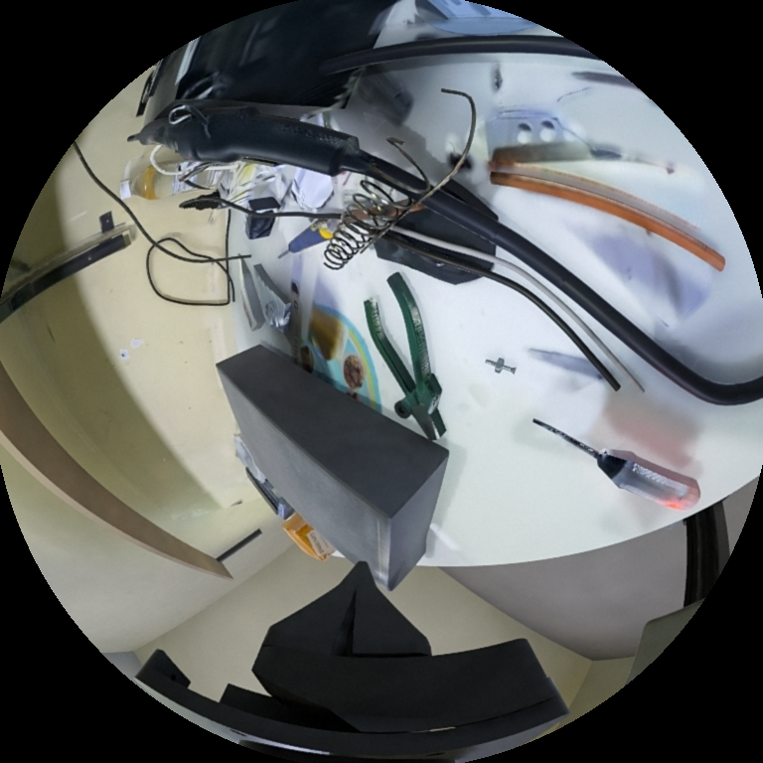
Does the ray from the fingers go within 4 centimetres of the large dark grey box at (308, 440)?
no
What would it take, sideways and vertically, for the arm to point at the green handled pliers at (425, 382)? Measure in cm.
4.4 centimetres to the right; 9.2 centimetres up
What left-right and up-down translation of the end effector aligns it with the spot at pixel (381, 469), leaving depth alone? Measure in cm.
1.0 centimetres to the right; 2.1 centimetres up
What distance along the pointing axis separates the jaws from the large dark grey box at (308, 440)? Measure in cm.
about 12.5 centimetres
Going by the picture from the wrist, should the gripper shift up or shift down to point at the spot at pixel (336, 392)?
up
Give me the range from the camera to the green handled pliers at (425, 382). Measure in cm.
about 20.9 centimetres
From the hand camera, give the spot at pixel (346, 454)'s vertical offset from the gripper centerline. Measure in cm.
3.0 centimetres up
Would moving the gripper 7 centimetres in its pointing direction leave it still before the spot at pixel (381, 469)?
yes
